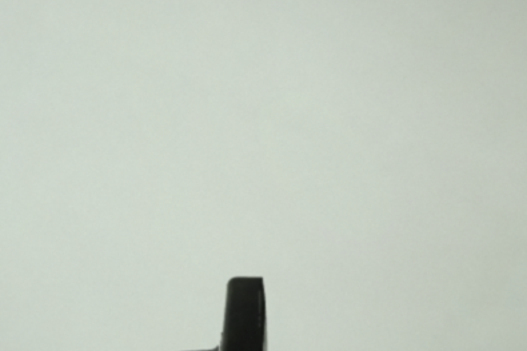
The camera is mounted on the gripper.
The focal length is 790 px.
Give the two-axis move, ignoring depth, that centers the gripper on the point at (7,87).
A) 151 millimeters to the left, 7 millimeters up B) 151 millimeters to the right, 7 millimeters up
Answer:
A
how much further forward from the fingertips to the point at (526,163)
A) 116 millimeters B) 222 millimeters
Answer:
B
What is the lateral distance, with direction, from the gripper tips to the point at (526,163)?
A) 97 millimeters to the right B) 97 millimeters to the left
Answer:
A
